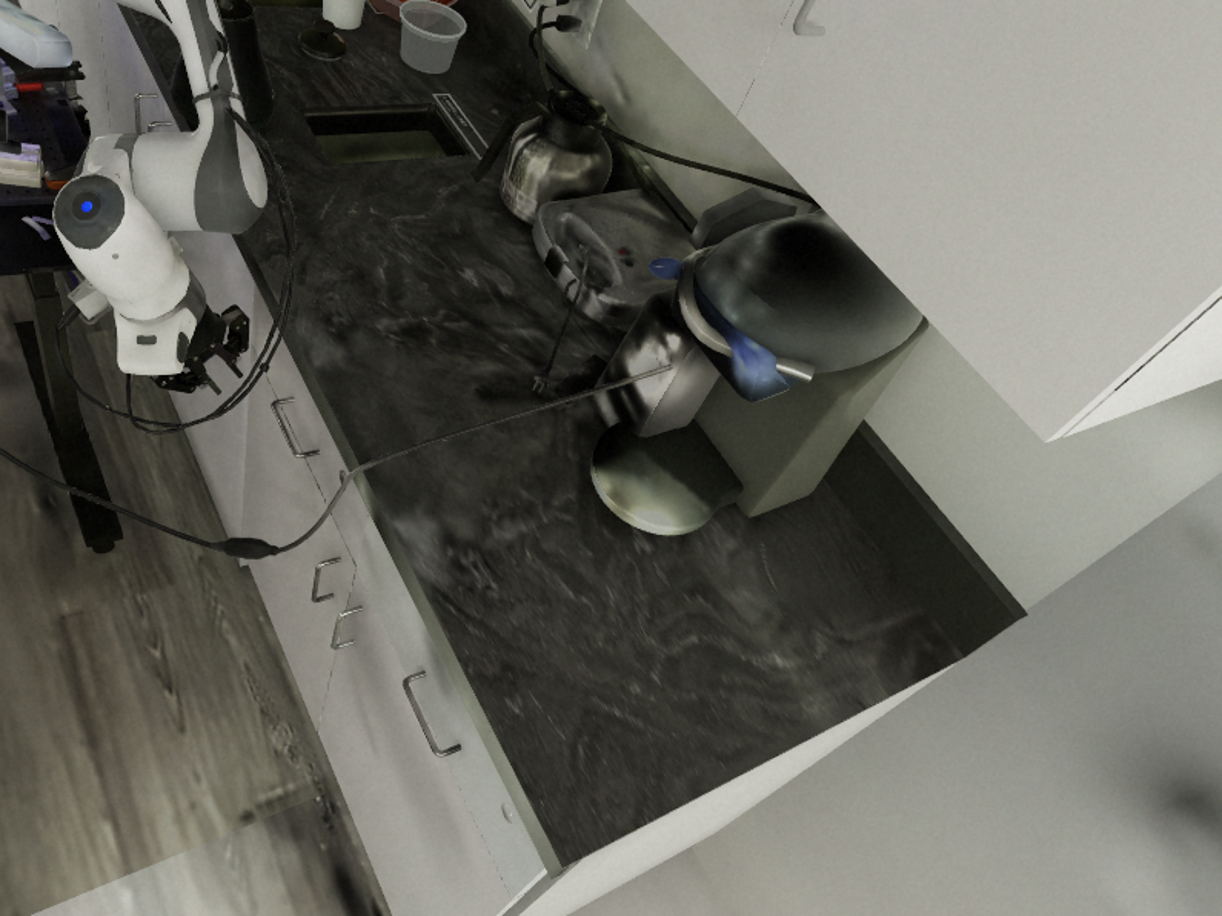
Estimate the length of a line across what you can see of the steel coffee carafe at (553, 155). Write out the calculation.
Actual span ≈ 17.0 cm
Opposite edges: (511, 215), (576, 123)
Apparent span = √((576 - 511)² + (215 - 123)²) = 113 px
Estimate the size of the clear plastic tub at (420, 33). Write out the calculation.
Actual span ≈ 13.1 cm
Opposite edges: (433, 1), (433, 73)
Apparent span = 73 - 1 = 72 px
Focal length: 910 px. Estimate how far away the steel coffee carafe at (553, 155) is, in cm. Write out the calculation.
Distance = focal length × actual span / apparent span = 910 × 17.0 / 113 = 136.9 cm
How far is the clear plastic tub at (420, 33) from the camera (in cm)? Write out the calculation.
Distance = focal length × actual span / apparent span = 910 × 13.1 / 72 = 165.6 cm
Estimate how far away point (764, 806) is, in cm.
156.4
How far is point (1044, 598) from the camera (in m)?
1.037
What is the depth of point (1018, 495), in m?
1.035
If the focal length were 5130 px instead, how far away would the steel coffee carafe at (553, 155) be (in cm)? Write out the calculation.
Distance = focal length × actual span / apparent span = 5130 × 17.0 / 113 = 771.8 cm
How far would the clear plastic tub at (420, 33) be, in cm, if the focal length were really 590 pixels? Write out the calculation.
Distance = focal length × actual span / apparent span = 590 × 13.1 / 72 = 107.3 cm
